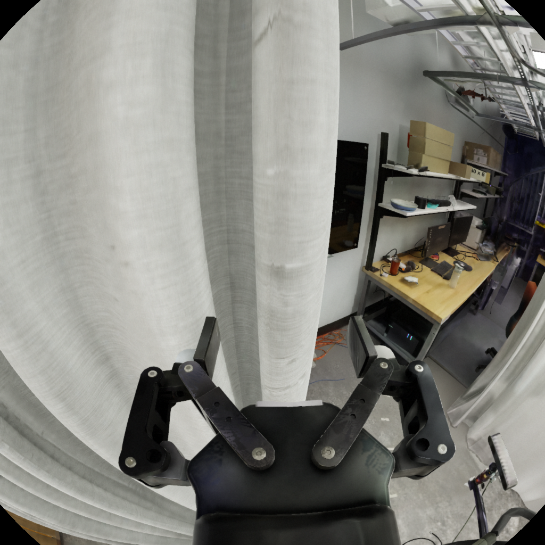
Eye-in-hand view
(1) Is pixel (269,114) more remote from the camera than pixel (247,328)? Yes or no?
Solution: no
(2) depth from camera for pixel (175,443)
Solution: about 37.7 cm
(3) Next: pixel (140,154) or pixel (304,294), which is closer to the camera?
Solution: pixel (140,154)
(4) How far off is pixel (195,92) from pixel (140,154)?
Solution: about 14.1 cm
(5) Depth estimate for pixel (175,146), please.
Solution: about 14.9 cm
(6) the depth at pixel (195,92)?
Solution: about 20.9 cm
